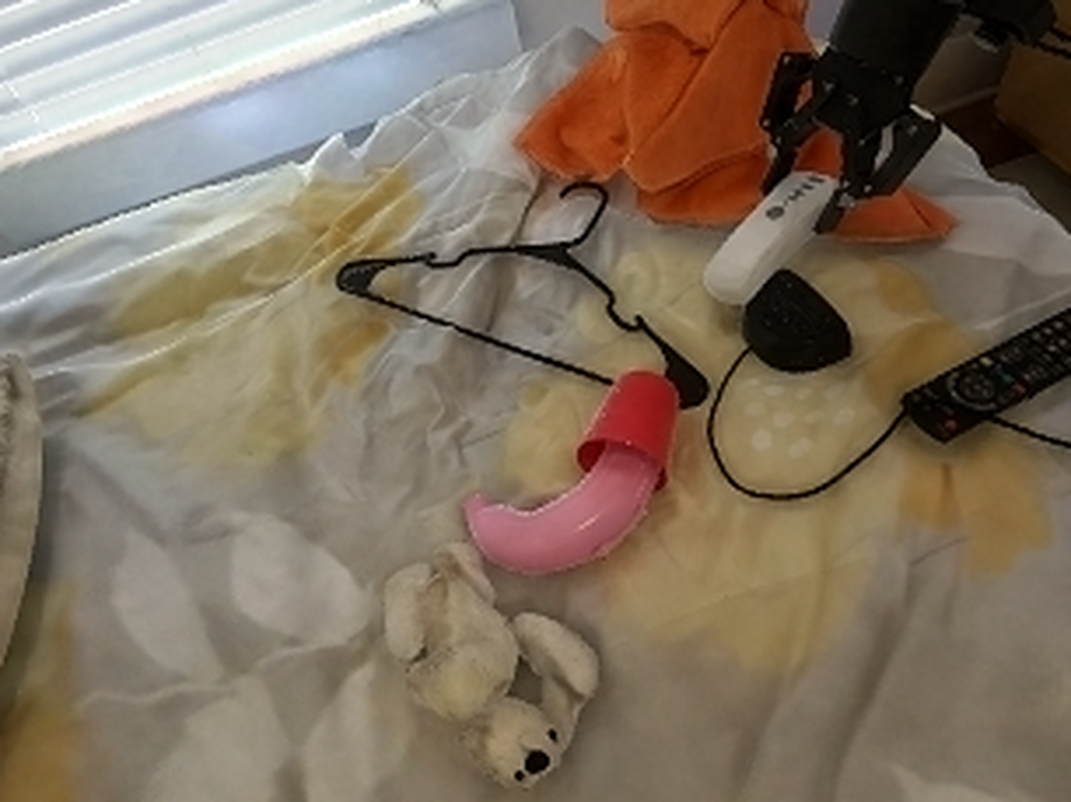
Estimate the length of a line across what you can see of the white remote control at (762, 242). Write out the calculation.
Physical span: about 13.9 cm
Endpoints: (712, 293), (829, 176)
Span in pixels = sqrt((829 - 712)^2 + (293 - 176)^2) = 165 px
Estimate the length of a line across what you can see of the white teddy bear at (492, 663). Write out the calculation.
Physical span: about 17.5 cm
Endpoints: (399, 570), (570, 742)
Span in pixels = sqrt((570 - 399)^2 + (742 - 570)^2) = 243 px
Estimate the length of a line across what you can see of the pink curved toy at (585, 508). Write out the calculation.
Physical span: about 15.1 cm
Endpoints: (481, 549), (657, 480)
Span in pixels = sqrt((657 - 481)^2 + (549 - 480)^2) = 189 px
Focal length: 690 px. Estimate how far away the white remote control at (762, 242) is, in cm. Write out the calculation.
Depth = focal length * physical span / span in pixels = 690 * 13.9 / 165 = 58.1 cm
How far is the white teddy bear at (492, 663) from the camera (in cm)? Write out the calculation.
Depth = focal length * physical span / span in pixels = 690 * 17.5 / 243 = 49.7 cm
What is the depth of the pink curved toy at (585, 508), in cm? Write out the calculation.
Depth = focal length * physical span / span in pixels = 690 * 15.1 / 189 = 55.1 cm
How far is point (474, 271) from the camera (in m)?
0.71
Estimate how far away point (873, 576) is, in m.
0.48
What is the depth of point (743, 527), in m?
0.53
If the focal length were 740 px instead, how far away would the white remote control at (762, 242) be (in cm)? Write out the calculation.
Depth = focal length * physical span / span in pixels = 740 * 13.9 / 165 = 62.3 cm
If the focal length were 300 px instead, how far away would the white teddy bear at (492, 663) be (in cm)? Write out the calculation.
Depth = focal length * physical span / span in pixels = 300 * 17.5 / 243 = 21.6 cm
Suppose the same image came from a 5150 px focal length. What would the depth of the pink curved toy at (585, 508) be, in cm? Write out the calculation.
Depth = focal length * physical span / span in pixels = 5150 * 15.1 / 189 = 411.5 cm
